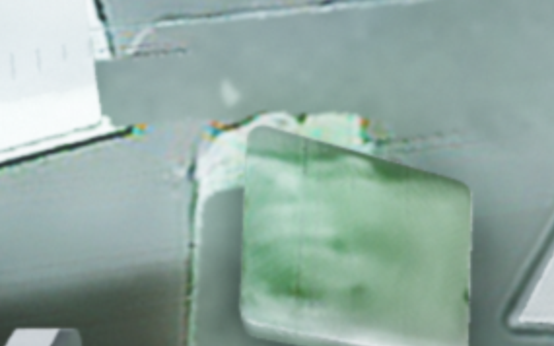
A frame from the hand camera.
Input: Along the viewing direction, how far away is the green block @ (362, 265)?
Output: I'd say 0.218 m.
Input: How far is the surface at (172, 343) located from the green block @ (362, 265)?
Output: Approximately 0.037 m.
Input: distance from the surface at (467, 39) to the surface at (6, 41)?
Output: About 0.090 m.
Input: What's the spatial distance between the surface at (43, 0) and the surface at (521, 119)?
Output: roughly 0.096 m
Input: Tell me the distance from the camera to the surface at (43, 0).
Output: It's 0.253 m away.
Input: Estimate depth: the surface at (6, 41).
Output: Approximately 0.250 m.
